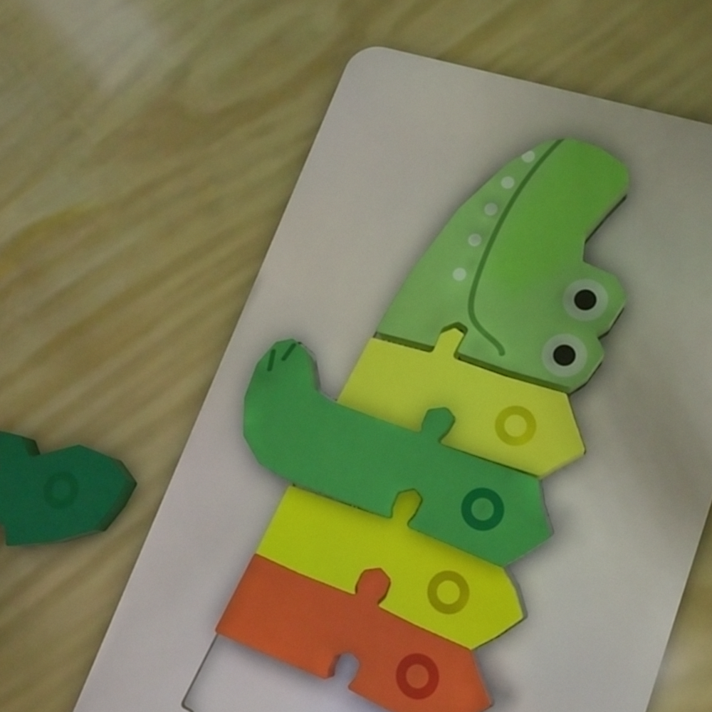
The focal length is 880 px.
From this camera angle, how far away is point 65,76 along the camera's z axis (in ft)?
0.901

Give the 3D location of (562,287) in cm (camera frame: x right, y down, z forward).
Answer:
(5.1, -1.7, 21.8)

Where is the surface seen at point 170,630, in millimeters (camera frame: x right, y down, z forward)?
(-47, 69, 220)

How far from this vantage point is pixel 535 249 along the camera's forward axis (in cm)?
22.2

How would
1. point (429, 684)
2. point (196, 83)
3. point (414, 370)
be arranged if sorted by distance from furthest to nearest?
point (196, 83)
point (414, 370)
point (429, 684)

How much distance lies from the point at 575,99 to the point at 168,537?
159mm

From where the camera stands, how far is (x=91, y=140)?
0.267m

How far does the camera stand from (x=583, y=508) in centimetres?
21.1

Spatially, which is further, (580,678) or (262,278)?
(262,278)

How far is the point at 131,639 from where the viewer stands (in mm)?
222

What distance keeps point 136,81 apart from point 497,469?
16.2 centimetres

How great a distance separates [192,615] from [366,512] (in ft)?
0.169

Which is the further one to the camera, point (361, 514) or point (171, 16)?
point (171, 16)

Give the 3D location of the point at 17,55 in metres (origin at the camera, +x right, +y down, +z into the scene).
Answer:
(-0.107, -0.096, 0.280)

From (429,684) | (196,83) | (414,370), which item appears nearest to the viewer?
(429,684)

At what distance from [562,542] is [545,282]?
64 millimetres

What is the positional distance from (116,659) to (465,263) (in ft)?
0.437

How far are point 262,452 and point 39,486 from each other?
0.064 meters

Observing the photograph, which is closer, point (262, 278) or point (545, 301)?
point (545, 301)

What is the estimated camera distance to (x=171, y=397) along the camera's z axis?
24.2cm

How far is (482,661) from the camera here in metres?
0.207

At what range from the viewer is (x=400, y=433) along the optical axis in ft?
0.702

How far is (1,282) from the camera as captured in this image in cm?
26.0
